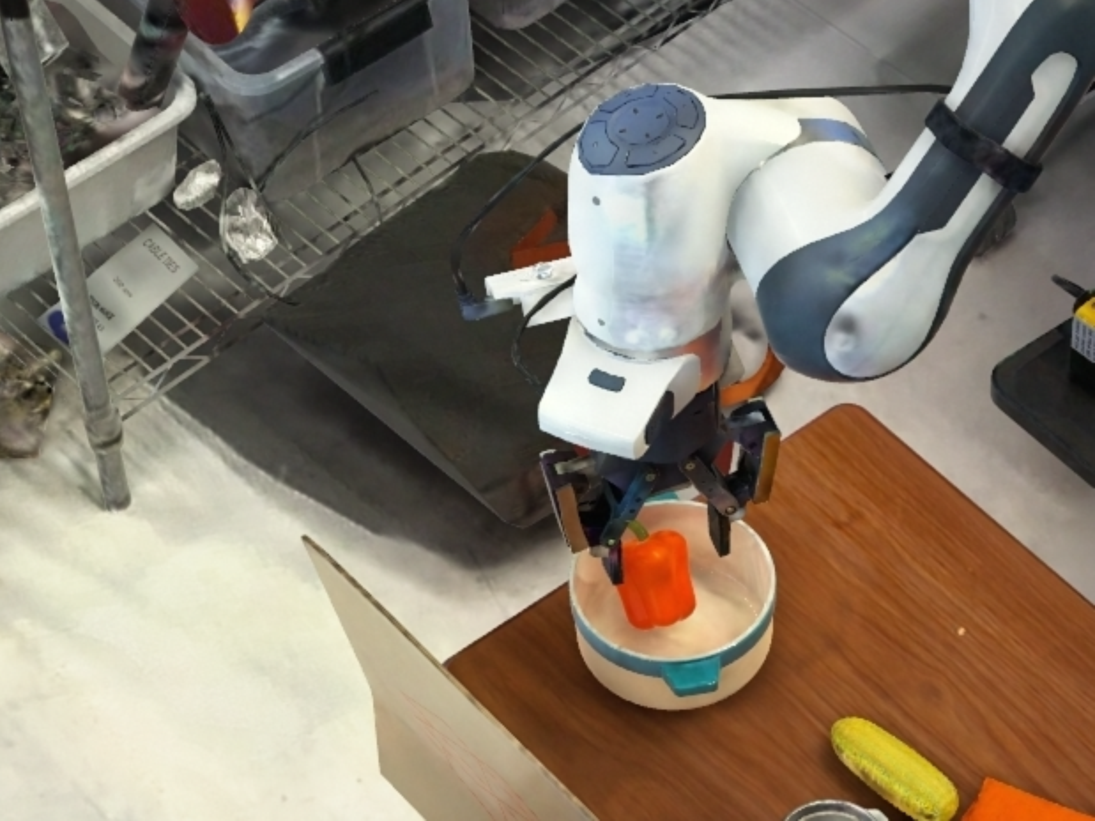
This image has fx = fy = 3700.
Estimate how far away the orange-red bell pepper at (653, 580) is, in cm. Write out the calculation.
True size ≈ 6.2 cm
Endpoints: (645, 527), (661, 626)
Apparent size = sqrt((661 - 645)^2 + (626 - 527)^2) = 100 px
Depth = focal length * true size / apparent size = 3700 * 6.2 / 100 = 229.4 cm
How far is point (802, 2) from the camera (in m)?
3.73
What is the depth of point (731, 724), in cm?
223.8
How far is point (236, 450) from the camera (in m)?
3.41
